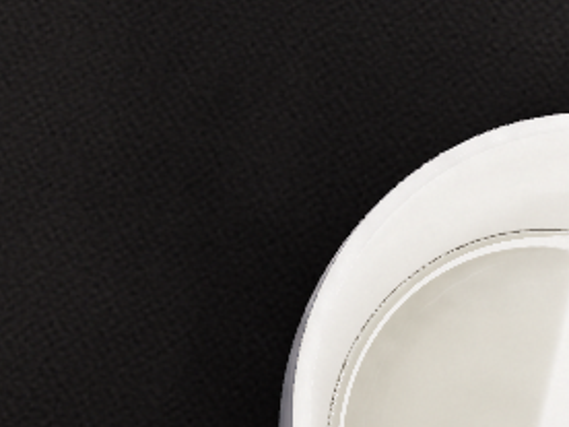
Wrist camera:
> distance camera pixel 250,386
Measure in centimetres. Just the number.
24.4
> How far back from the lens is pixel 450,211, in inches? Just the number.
8.3
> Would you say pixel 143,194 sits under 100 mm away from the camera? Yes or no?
No
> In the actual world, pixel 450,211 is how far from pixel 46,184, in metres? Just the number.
0.091
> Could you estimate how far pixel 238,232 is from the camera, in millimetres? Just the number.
252
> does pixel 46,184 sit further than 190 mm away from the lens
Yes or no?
Yes
